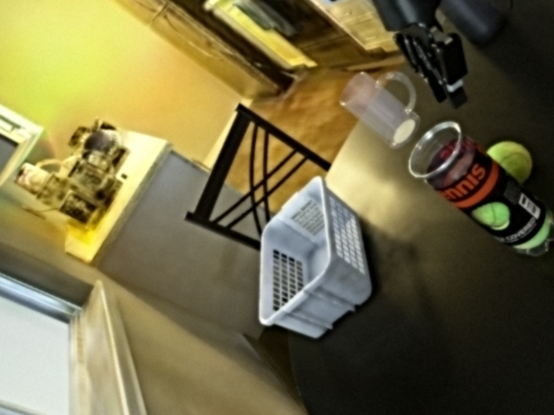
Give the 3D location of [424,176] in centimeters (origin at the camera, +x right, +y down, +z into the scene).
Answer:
(16.7, -3.5, 58.9)

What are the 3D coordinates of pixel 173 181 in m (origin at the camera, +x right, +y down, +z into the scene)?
(-0.469, -0.119, 2.494)

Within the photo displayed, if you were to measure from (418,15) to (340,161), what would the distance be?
69.7cm

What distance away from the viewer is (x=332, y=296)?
911mm

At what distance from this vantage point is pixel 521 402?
22.98 inches

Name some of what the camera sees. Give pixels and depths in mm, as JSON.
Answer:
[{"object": "chair", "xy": [207, 203], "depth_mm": 1659}, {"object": "clear mug", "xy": [368, 92], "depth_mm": 1026}, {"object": "white container", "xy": [297, 232], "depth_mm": 1146}, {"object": "tennis ball can", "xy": [474, 195], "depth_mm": 597}]

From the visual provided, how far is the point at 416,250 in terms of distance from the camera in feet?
2.888

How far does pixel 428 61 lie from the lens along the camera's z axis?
639 millimetres

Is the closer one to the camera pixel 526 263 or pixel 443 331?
pixel 526 263

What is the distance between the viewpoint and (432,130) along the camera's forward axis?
627mm

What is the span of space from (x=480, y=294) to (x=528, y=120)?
0.999ft

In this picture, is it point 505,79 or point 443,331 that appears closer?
point 443,331

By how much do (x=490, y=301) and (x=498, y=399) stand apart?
0.136 m

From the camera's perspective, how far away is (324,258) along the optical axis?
3.657ft

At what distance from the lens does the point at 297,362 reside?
998mm

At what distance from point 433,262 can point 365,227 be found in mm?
234

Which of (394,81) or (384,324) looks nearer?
(384,324)

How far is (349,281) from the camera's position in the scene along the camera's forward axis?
2.910 ft
